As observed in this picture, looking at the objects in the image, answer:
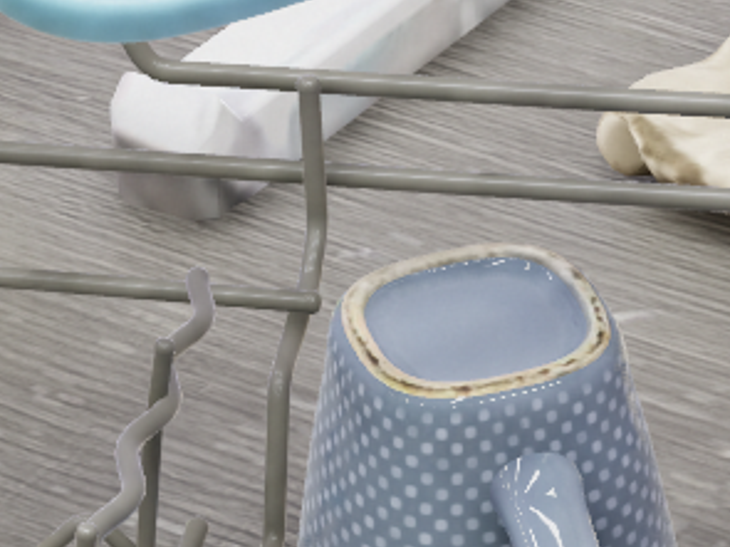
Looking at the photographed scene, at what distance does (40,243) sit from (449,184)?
14.7cm

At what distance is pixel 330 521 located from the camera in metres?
0.762

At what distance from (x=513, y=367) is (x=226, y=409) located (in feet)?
0.608

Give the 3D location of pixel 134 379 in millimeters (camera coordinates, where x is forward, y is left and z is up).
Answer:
(935, 47, -22)

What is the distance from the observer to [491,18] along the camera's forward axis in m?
1.073

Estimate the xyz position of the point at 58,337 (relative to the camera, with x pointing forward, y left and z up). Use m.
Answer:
(0.952, 0.064, -0.013)

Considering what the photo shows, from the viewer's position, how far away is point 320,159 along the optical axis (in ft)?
2.852

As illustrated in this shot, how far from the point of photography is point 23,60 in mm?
1066

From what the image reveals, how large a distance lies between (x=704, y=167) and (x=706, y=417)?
71 mm

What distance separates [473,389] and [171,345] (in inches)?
2.76

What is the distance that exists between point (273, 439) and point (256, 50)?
18.0 centimetres

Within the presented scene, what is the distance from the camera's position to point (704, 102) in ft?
2.788

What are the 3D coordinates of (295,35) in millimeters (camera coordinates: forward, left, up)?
(1018, 16, 53)

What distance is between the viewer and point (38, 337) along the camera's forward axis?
3.123ft

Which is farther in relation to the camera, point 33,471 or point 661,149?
point 661,149

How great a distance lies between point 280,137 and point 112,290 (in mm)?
142

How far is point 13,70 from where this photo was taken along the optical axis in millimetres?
1062

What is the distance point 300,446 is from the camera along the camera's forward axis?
0.909 m

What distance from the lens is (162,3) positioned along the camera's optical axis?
0.674 meters
